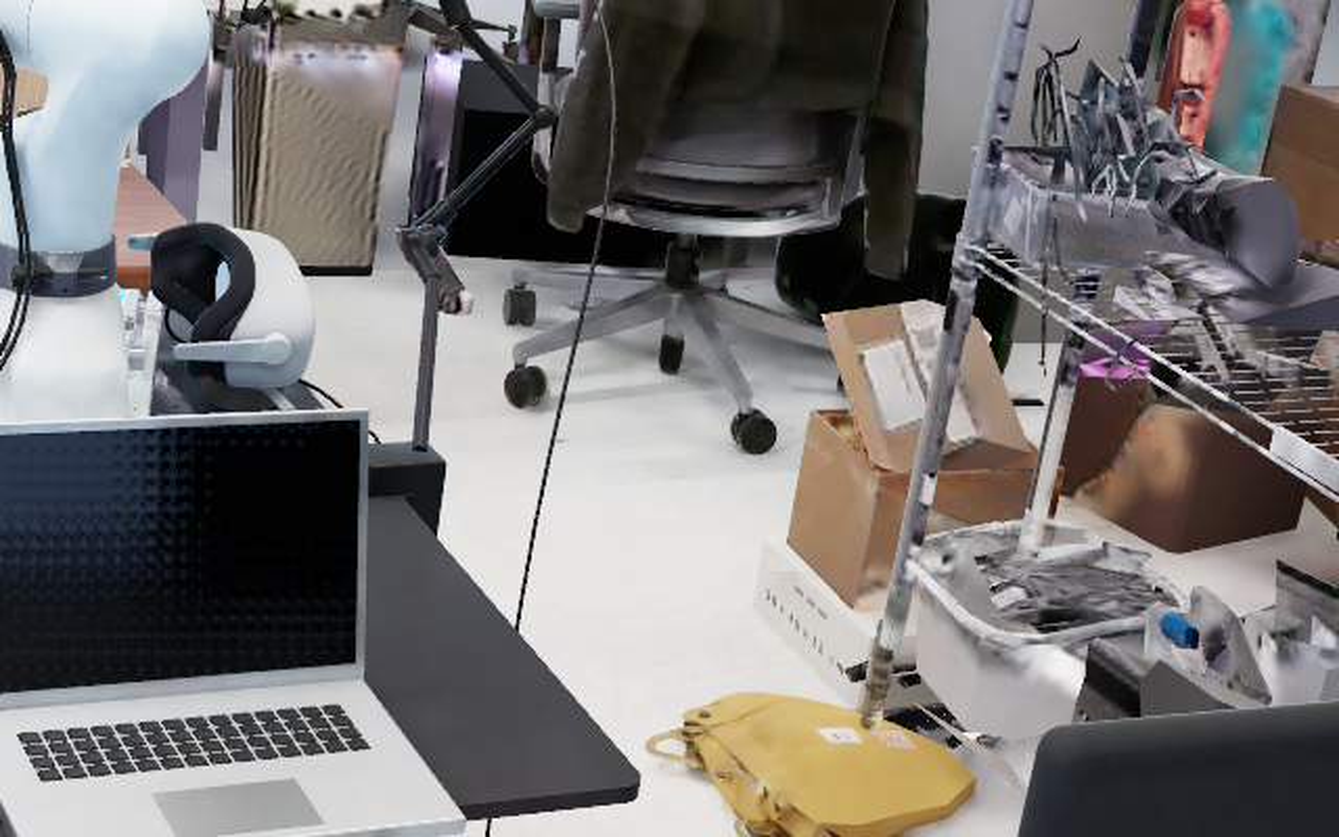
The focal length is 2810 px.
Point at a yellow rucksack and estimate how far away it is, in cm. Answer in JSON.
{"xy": [844, 779], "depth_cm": 361.4}
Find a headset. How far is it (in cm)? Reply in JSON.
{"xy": [250, 308], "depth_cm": 252.5}
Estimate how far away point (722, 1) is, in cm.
437.0
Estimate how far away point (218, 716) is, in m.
2.057
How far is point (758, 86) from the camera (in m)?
4.453
